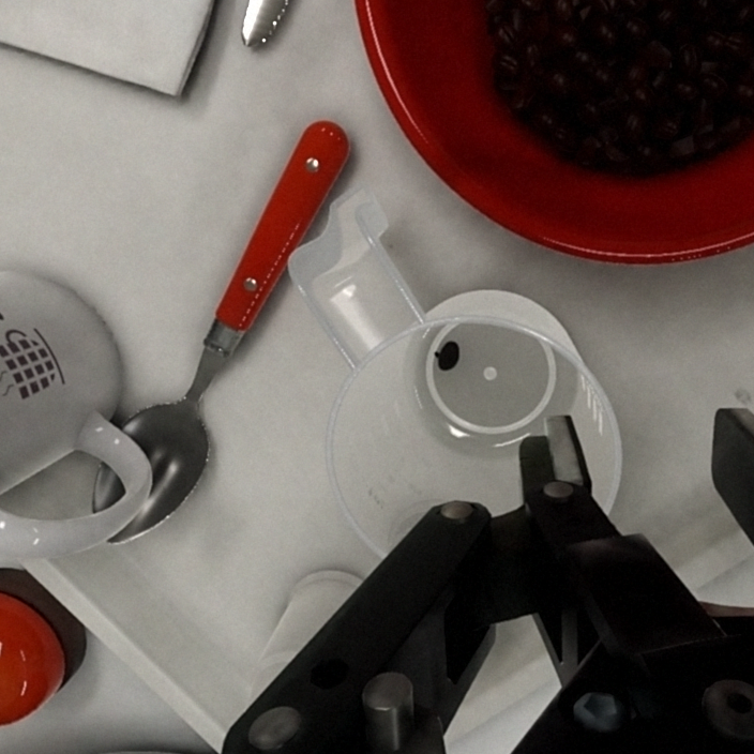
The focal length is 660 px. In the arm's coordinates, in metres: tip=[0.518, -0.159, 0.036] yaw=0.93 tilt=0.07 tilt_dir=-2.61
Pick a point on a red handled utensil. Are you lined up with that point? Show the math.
Red handled utensil: at (163, 437)
Spot straight below the gripper: (603, 351)
Offset right in the image ≈ -0.185 m
Offset up in the image ≈ -0.032 m
Image right, in the arm's axes = (cos(yaw), sin(yaw)) = (cos(0.93), sin(0.93)) = (0.598, 0.802)
Image up, in the arm's axes = (-sin(yaw), cos(yaw)) = (-0.802, 0.598)
Move = offset right × image right + offset up × image up = -0.185 × (0.598, 0.802) + (-0.032) × (-0.802, 0.598) = (-0.085, -0.168) m
New position = tip + move = (0.518, -0.159) + (-0.085, -0.168) = (0.433, -0.327) m
Length of the move = √((-0.085)² + (-0.168)²) = 0.188 m
Lined up (within 0.02 m)? 0.188 ≥ 0.02, so no
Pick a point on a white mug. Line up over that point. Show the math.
White mug: at (12, 372)
Spot straight below the gripper: (603, 351)
Offset right in the image ≈ -0.200 m
Offset up in the image ≈ 0.013 m, ignoring height (the point only appears below the landing spot because of the viewpoint)
Image right, in the arm's axes = (cos(yaw), sin(yaw)) = (cos(0.93), sin(0.93)) = (0.598, 0.802)
Image up, in the arm's axes = (-sin(yaw), cos(yaw)) = (-0.802, 0.598)
Move = offset right × image right + offset up × image up = -0.200 × (0.598, 0.802) + 0.013 × (-0.802, 0.598) = (-0.130, -0.153) m
New position = tip + move = (0.518, -0.159) + (-0.130, -0.153) = (0.388, -0.312) m
Length of the move = √((-0.130)² + (-0.153)²) = 0.201 m
Lined up to begin with (within 0.02 m)? 0.201 ≥ 0.02, so no
